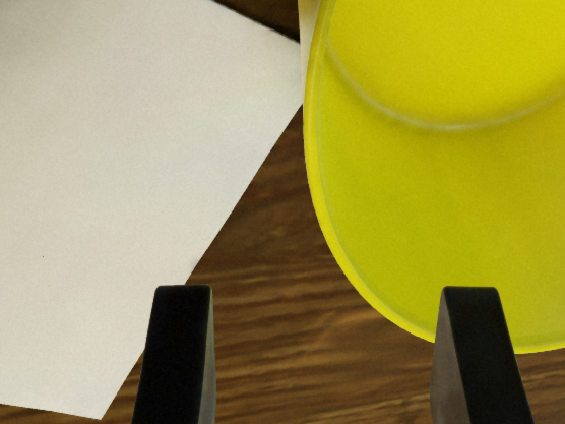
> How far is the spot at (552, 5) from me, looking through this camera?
Along the camera's viewing axis, the spot at (552, 5) is 270 mm out.
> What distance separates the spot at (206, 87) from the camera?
The spot at (206, 87) has a depth from the camera of 239 mm.
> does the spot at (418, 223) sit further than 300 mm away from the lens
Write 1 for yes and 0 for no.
0
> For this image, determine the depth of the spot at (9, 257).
Looking through the camera, the spot at (9, 257) is about 242 mm away.
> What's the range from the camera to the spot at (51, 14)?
By my estimate, the spot at (51, 14) is 212 mm from the camera.
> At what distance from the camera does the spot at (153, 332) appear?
The z-distance from the camera to the spot at (153, 332) is 119 mm.
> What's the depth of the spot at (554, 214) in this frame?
Looking through the camera, the spot at (554, 214) is about 270 mm away.
